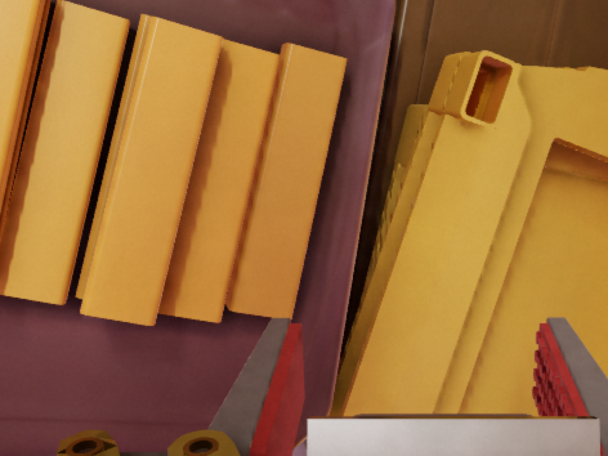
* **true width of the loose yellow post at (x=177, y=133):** 32 millimetres
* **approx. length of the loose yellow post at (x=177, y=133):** 137 millimetres
